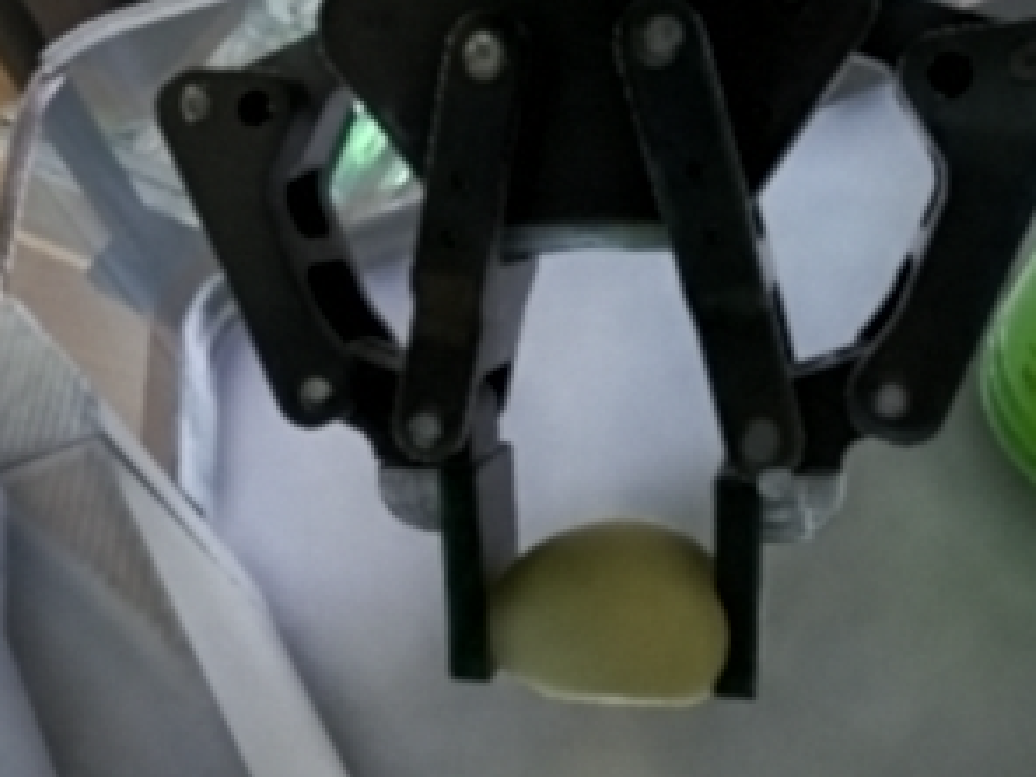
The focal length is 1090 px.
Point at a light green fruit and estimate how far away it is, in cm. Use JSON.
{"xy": [575, 586], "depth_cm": 16.9}
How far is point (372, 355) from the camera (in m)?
0.181
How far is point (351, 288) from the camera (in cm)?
19.3
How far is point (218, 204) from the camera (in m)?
0.171
